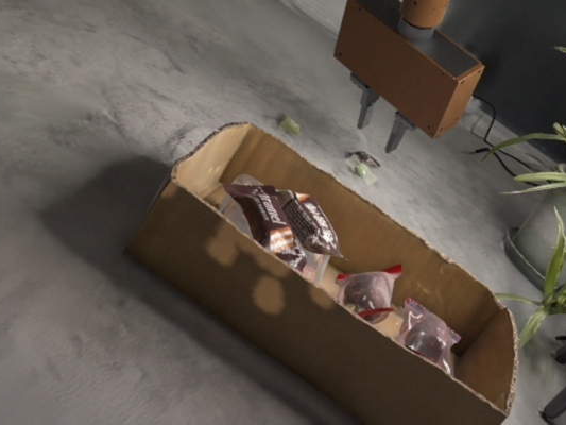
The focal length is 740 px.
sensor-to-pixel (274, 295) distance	45.9 cm
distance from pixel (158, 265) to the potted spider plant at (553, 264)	38.4 cm
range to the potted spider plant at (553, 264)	67.8 cm
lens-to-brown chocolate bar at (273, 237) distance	50.2 cm
